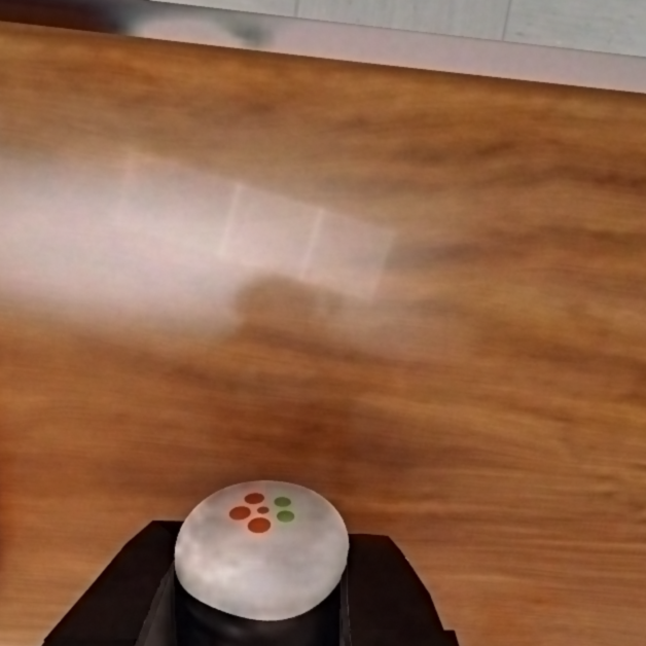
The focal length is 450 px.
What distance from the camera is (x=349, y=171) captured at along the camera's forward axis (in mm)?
110

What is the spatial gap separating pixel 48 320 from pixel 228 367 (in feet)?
0.157

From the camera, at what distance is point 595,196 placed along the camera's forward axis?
0.378ft

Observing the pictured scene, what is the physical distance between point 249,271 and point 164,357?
0.107 ft

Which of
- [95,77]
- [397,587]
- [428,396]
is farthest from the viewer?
[428,396]

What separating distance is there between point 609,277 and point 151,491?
137mm

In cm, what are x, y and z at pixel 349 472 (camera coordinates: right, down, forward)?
(0.7, 4.2, 12.9)

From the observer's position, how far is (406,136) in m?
0.109

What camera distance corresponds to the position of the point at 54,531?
12.8 cm

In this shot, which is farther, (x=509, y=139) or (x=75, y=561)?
(x=75, y=561)

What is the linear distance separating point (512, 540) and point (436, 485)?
30 mm

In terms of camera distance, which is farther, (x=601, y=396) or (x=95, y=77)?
(x=601, y=396)

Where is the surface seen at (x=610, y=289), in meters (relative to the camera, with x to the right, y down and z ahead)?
(0.075, -0.009, 0.121)

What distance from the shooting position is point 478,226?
0.115m

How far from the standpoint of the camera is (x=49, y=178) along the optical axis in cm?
10.6

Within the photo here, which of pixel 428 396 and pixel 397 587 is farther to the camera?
pixel 428 396

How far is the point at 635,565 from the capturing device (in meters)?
0.142

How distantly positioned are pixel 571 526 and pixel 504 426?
40mm

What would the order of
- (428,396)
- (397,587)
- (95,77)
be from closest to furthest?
(397,587) → (95,77) → (428,396)

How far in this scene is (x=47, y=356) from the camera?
116 millimetres

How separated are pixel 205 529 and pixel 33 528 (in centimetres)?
8.1

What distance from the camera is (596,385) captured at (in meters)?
0.127

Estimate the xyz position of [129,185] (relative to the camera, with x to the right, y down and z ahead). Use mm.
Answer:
(-47, -33, 108)
